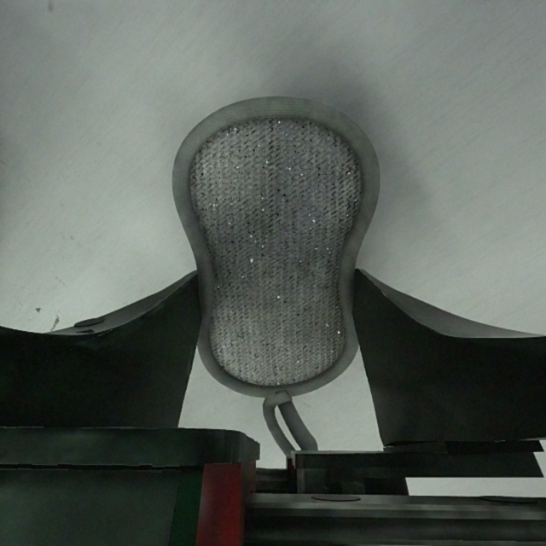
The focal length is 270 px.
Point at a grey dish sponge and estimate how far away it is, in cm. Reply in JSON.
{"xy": [286, 258], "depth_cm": 13.5}
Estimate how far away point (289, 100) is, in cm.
10.8
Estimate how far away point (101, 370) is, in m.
0.065
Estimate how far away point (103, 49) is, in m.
0.158
